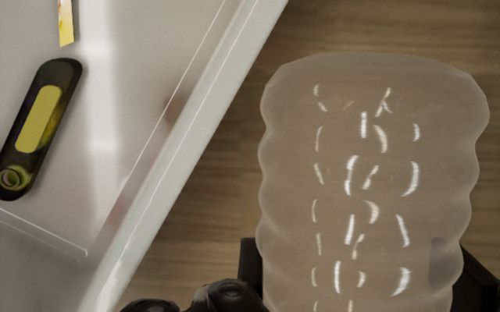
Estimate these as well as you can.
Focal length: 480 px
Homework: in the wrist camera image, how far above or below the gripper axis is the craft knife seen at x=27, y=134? To bring the jaws onto the craft knife seen at x=27, y=134 vertically in the wrist view, the gripper should travel 0.8 inches up.
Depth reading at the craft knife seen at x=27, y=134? Relative to the camera, the craft knife seen at x=27, y=134 sits at a depth of 11.3 inches.
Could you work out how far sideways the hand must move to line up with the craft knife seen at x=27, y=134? The off-center distance of the craft knife seen at x=27, y=134 from the gripper centerline is 6.7 inches to the left.
